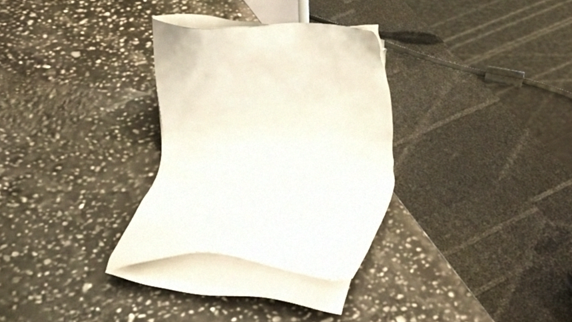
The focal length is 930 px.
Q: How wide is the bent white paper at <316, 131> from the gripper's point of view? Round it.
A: around 11 centimetres
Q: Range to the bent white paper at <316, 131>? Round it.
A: around 41 centimetres
